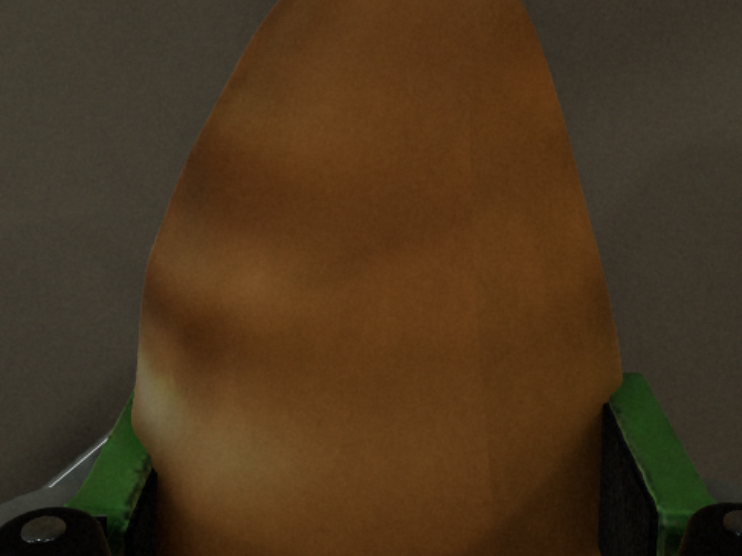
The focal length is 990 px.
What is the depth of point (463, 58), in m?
0.12
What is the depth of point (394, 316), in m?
0.12
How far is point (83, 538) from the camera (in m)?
0.10
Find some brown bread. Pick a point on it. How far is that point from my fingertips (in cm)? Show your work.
Where the fingertips would meet: pixel (390, 426), depth ~ 15.4 cm
Brown bread: pixel (422, 193), depth ~ 11.9 cm
Forward = object depth - fingertip depth = 11.9 - 15.4 = -3.5 cm
Right of the fingertips ~ 0.4 cm
Down from the fingertips ~ -3.5 cm
Total distance = sqrt(forward**2 + right**2 + down**2) = sqrt((-3.5)**2 + 0.4**2 + (-3.5)**2) = 5.0 cm
